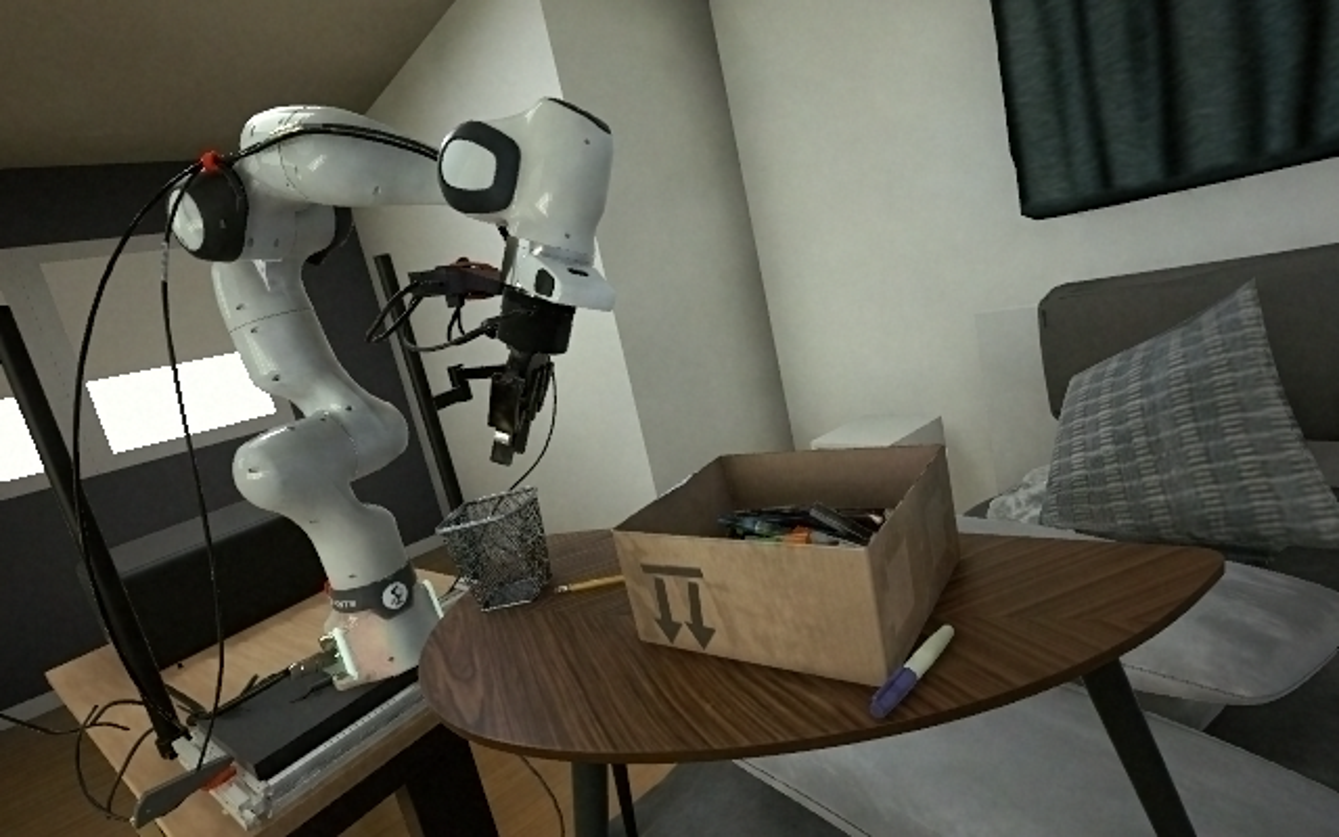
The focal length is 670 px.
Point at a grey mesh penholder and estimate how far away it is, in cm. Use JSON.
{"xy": [524, 593], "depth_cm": 73.3}
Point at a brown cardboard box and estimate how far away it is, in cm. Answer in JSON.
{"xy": [919, 551], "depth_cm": 51.1}
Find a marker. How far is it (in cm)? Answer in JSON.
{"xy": [913, 672], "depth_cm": 44.8}
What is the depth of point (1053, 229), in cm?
187.2
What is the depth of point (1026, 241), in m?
1.935
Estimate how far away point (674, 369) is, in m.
2.431
